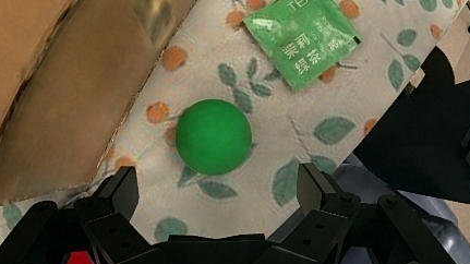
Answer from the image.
Operator: Could you tell me whether the green ball would fit into a gap 100 mm wide? Reply YES or NO.
Robot: YES
Operator: Which lies at the greater depth: the green tea packet or the green ball? Answer in a sentence.
Robot: Between the green ball and the green tea packet, the one that lies farther from the camera is the green tea packet.
